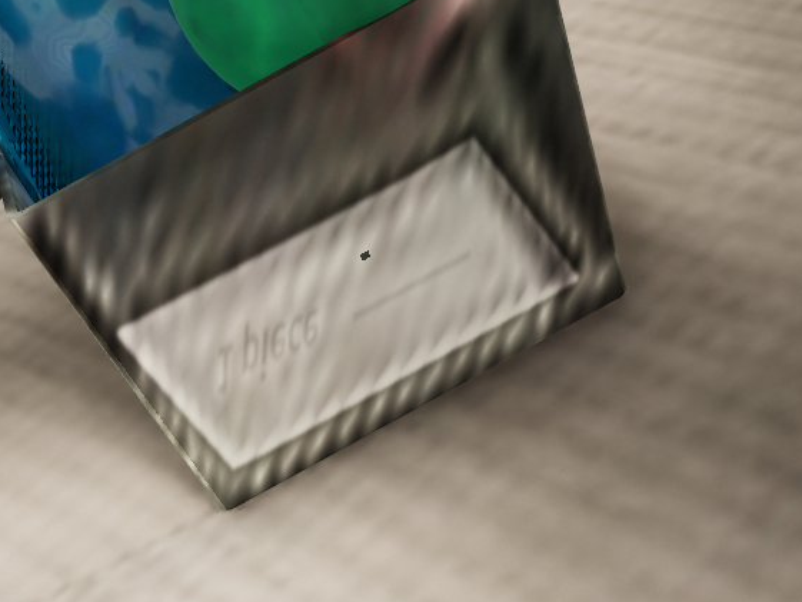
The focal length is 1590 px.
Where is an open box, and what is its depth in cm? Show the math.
Location: (433, 156)
Edge pixels: (98, 341), (575, 76)
Apparent size = √((575 - 98)² + (341 - 76)²) = 546 px
Physical size ≈ 10.3 cm
Distance from the camera = focal length · physical size / apparent size = 1590 · 10.3 / 546 = 30.0 cm
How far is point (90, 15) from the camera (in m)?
0.325
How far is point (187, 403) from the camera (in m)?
0.310
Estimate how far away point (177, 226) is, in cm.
28.7
